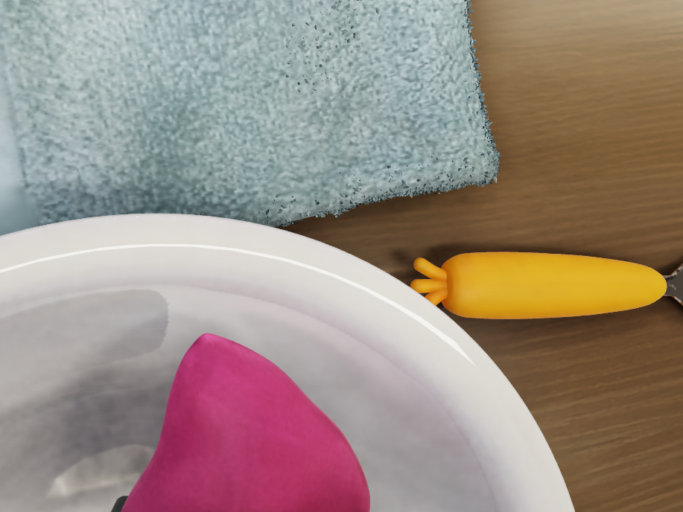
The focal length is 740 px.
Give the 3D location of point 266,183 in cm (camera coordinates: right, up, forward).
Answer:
(-2.1, 2.0, 20.5)

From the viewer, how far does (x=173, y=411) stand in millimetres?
160

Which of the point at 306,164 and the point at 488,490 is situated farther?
the point at 306,164

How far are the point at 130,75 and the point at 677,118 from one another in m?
0.205

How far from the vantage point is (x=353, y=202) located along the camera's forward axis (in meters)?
0.214

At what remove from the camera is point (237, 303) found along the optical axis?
6.65 inches

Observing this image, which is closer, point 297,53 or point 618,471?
point 297,53

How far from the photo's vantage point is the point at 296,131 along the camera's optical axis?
0.212m

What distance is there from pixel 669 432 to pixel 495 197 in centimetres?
11.2

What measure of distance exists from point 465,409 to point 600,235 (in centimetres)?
12.5

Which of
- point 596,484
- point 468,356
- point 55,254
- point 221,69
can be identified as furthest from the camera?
point 596,484

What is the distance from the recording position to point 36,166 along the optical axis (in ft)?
0.585

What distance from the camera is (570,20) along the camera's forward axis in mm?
271

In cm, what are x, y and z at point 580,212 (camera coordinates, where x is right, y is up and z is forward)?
(8.5, 1.6, 27.2)

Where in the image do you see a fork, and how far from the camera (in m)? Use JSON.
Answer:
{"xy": [575, 286], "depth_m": 0.250}

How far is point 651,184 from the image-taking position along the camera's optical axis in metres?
0.283

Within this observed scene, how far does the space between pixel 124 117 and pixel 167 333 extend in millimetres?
58

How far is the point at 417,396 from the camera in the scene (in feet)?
0.599
